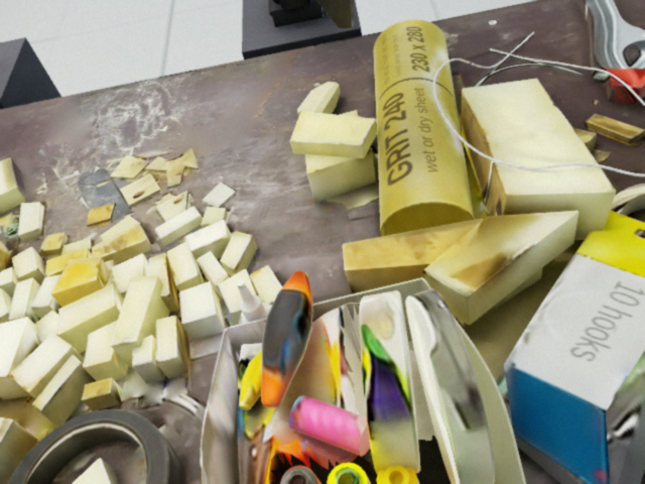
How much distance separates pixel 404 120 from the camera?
0.518 metres

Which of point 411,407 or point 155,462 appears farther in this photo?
point 155,462

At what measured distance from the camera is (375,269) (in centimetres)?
45.0

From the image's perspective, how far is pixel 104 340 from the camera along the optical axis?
476 mm

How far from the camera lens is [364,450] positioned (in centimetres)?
37.8

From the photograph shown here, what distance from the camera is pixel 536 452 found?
0.379 meters

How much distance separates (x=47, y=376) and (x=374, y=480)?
24.6 centimetres

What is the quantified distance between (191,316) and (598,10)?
1.636 feet

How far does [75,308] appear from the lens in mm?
496

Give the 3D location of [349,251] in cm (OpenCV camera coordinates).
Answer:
(1.9, 0.7, 46.3)

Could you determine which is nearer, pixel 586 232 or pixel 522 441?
pixel 522 441

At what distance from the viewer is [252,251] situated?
1.753 ft

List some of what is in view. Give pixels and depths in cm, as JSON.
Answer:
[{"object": "flat yellow foam block", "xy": [345, 129], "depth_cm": 54.0}]

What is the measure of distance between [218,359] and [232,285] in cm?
8.3

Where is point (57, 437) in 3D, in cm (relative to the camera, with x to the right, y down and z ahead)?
(-18.0, 13.3, 43.6)

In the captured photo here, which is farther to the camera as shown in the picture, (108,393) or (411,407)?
(108,393)

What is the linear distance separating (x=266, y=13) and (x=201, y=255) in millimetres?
387

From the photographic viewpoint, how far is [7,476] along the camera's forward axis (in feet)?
1.435
